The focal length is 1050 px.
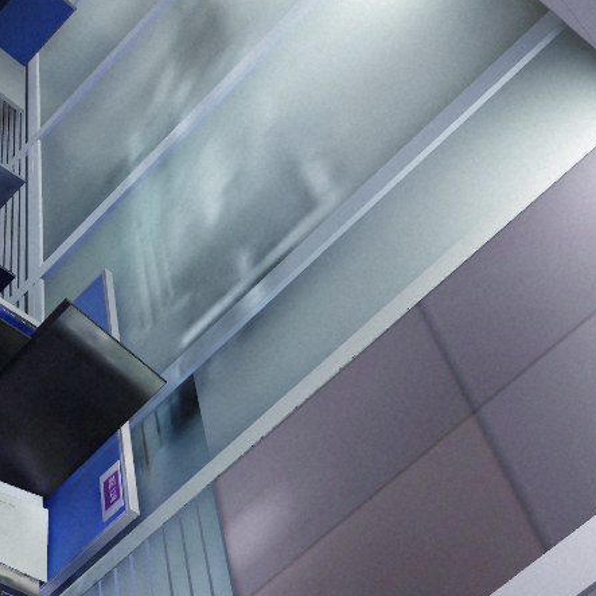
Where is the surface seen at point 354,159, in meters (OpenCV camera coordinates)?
(0.164, -0.397, 3.063)

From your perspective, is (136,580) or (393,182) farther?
(393,182)

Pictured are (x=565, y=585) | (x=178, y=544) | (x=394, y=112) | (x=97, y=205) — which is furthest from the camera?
(x=97, y=205)

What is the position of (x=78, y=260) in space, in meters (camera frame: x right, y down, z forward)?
(-0.839, -0.141, 4.127)

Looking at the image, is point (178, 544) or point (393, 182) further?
point (393, 182)

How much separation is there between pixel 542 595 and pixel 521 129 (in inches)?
48.83

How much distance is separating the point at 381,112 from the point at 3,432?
1.425 meters

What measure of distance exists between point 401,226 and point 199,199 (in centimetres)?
113.4

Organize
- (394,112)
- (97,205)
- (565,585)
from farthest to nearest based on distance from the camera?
(97,205) > (394,112) > (565,585)

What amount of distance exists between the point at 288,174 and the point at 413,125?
1.679 feet

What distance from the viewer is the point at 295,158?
332.8 centimetres

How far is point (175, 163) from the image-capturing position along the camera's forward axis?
13.057 feet

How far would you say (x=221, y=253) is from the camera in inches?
130.80

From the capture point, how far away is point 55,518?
301.5 centimetres

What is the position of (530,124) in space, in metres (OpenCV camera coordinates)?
(0.563, -0.419, 2.556)

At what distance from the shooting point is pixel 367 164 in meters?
2.993

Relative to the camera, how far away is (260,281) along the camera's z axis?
3.015 metres

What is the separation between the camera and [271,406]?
104.87 inches

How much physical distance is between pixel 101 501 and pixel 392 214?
3.629ft

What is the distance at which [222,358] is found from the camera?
2.964 m

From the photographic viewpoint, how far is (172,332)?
10.686 ft

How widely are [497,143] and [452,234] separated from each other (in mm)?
272

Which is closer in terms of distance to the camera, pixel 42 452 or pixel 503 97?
pixel 503 97
